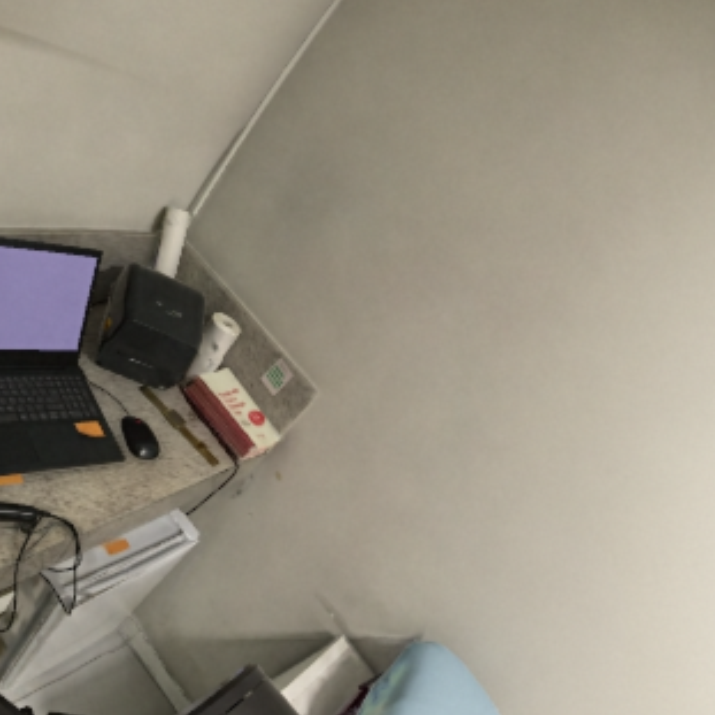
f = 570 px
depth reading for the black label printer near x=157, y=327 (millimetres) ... 1070
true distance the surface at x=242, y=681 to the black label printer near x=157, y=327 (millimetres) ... 879
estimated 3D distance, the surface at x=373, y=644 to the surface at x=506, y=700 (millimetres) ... 335
